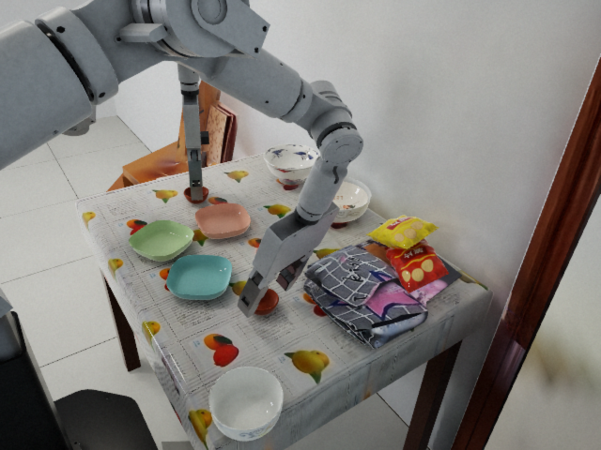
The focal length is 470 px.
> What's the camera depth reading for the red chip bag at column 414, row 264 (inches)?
43.4 inches
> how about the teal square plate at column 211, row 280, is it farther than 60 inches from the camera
no
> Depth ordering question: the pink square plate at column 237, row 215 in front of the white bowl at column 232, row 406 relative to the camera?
no
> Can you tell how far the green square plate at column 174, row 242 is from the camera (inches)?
49.4 inches
